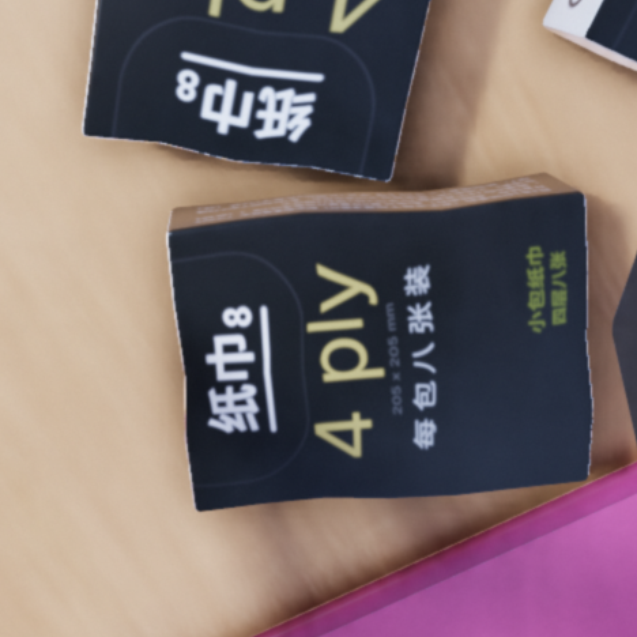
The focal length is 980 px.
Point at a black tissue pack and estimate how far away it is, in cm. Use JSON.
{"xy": [417, 294], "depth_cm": 14.9}
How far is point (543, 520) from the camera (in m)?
0.177
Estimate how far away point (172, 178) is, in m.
0.167
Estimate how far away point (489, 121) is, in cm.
16.4
